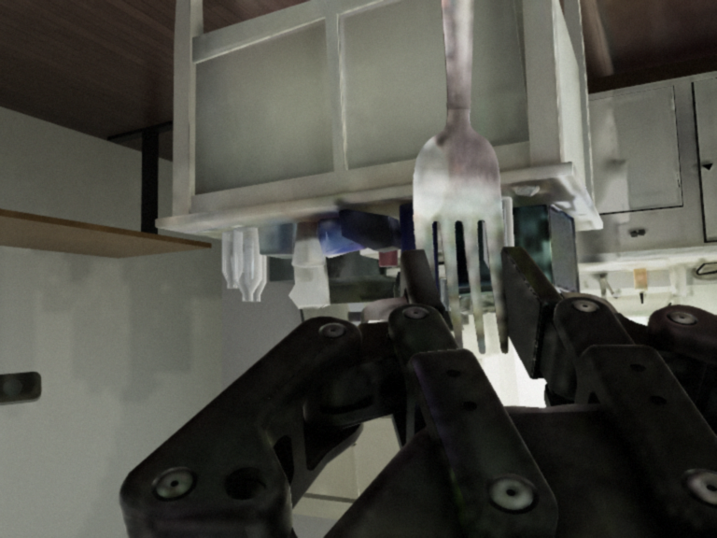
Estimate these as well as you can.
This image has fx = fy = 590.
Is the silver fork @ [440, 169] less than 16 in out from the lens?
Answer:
Yes
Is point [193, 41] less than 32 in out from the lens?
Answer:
No
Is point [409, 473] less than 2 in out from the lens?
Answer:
No
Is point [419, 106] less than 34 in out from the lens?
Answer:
No
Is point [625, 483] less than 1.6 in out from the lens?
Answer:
No
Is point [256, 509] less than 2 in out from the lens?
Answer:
No
